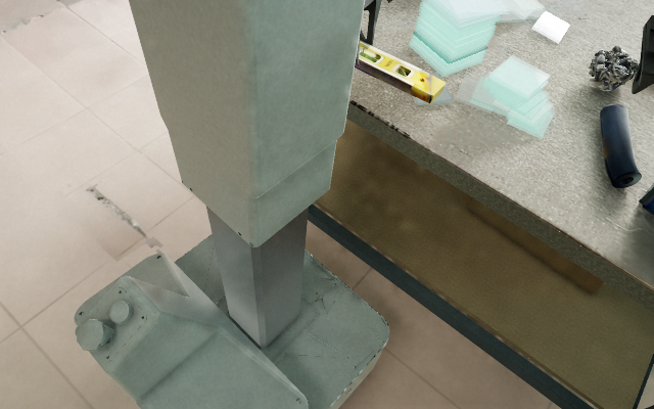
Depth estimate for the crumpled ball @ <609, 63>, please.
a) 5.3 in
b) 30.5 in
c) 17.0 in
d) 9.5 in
b) 30.5 in
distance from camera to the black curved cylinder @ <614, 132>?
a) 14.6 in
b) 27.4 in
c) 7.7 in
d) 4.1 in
b) 27.4 in
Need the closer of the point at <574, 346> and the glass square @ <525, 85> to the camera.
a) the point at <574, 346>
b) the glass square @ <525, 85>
b) the glass square @ <525, 85>
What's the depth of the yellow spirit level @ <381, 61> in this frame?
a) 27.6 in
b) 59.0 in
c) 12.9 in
a) 27.6 in
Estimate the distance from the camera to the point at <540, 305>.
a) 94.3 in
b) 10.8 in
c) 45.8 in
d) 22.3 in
c) 45.8 in
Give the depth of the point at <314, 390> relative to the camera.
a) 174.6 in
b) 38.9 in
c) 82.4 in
b) 38.9 in
